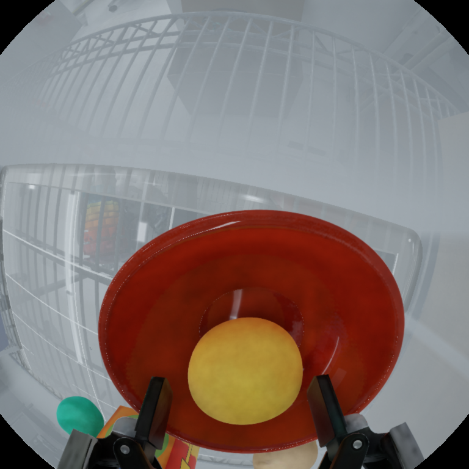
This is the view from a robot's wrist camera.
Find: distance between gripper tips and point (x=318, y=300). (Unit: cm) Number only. 6.5
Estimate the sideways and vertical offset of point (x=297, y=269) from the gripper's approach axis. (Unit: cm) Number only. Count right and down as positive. [3.1, -5.2]
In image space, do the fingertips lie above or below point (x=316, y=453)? above
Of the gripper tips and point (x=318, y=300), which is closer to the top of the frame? point (x=318, y=300)
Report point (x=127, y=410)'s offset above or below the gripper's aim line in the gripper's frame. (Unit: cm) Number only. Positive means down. 11.9
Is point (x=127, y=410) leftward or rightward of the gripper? left
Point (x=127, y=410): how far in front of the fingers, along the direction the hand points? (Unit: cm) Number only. 1.0
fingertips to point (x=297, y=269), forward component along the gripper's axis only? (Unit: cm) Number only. 3.1
